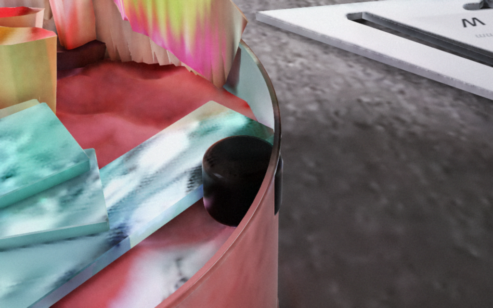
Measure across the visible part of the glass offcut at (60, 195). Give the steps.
True size ≈ 2.6 cm
Endpoints: (10, 204), (102, 189)
Size in the image = sqrt((102 - 10)^2 + (204 - 189)^2) = 93 px
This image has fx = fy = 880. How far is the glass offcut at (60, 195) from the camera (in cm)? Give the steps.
Depth = focal length * true size / size in the image = 880 * 2.6 / 93 = 24.6 cm
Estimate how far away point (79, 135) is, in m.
0.311
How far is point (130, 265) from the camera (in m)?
0.252
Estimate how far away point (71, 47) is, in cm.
33.6
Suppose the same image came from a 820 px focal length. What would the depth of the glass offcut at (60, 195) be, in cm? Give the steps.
Depth = focal length * true size / size in the image = 820 * 2.6 / 93 = 22.9 cm
